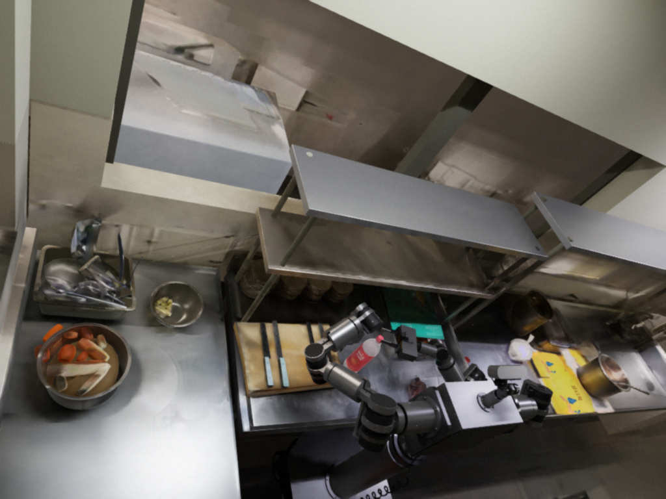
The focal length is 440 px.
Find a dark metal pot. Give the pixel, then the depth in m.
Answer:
[523,314], 2.878 m

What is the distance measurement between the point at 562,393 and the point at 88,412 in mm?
2665

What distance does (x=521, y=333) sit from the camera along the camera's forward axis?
295.7 centimetres

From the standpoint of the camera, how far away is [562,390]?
110.67 inches

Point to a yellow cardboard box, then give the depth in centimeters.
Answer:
(564, 374), 293.8 centimeters

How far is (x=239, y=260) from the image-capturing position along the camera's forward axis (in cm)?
200.9

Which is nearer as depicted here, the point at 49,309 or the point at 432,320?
the point at 49,309

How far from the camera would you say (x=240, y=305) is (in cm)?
200.0

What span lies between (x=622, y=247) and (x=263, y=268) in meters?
1.799

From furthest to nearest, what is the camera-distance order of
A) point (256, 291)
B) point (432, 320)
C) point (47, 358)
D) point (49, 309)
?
point (432, 320) → point (256, 291) → point (49, 309) → point (47, 358)

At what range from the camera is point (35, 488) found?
1267 mm

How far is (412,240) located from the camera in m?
2.147

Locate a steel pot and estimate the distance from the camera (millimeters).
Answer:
(591, 377), 2891 millimeters

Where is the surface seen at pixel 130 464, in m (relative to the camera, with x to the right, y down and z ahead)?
(-0.655, 0.695, 1.415)

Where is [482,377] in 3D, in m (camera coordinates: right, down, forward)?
(0.701, 0.604, 2.058)

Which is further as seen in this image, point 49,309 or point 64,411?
point 49,309

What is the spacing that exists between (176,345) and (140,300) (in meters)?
0.243

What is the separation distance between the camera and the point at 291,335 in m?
1.961

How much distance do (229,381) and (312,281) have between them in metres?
0.617

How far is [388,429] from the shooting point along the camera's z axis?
4.538ft

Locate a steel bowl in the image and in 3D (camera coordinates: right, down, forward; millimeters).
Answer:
[167,305], at (-676, 230, 1789)

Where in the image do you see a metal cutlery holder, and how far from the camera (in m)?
[71,270], 1.585 m
